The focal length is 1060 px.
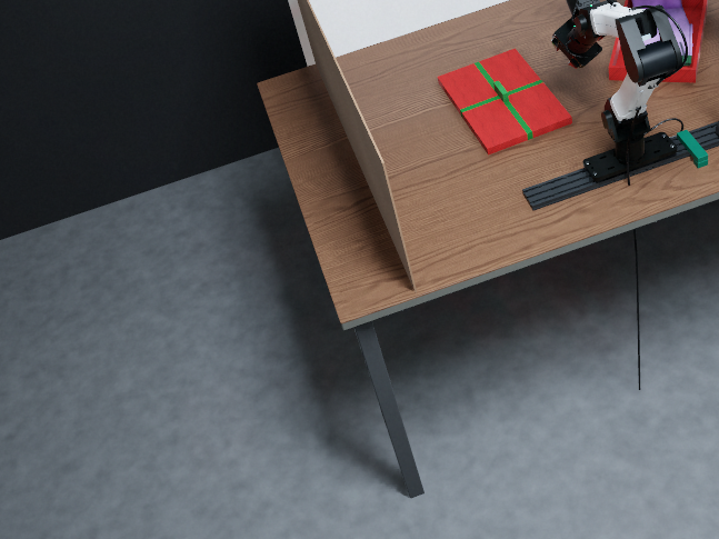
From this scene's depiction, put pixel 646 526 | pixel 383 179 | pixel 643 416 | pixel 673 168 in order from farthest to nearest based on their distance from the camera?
1. pixel 643 416
2. pixel 646 526
3. pixel 673 168
4. pixel 383 179

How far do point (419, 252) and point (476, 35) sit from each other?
0.799m

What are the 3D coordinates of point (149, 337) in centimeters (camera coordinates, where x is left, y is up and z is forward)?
(64.9, -20.9, 331.6)

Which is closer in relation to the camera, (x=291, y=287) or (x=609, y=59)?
(x=609, y=59)

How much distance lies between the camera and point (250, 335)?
3.233 meters

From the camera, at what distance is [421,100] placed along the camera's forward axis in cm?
264.2

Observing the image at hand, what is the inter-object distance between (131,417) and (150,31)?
1224 mm

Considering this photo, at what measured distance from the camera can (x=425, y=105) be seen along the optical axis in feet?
8.617

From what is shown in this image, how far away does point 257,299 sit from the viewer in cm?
333.1

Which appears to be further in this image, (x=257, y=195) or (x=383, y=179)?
(x=257, y=195)

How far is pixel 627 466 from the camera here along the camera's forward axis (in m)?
2.655

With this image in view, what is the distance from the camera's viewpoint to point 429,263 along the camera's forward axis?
224.8 cm

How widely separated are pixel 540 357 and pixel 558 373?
0.254ft

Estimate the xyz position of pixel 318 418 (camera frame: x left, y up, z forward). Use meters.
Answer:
(0.113, -0.413, 2.964)

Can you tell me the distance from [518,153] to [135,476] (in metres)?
1.396

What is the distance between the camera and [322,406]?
2989mm

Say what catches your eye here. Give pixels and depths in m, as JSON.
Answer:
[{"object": "lid", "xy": [511, 100], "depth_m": 2.536}, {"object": "box", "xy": [695, 3], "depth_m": 2.658}]

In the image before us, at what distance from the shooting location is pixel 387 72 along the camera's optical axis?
275.3 centimetres
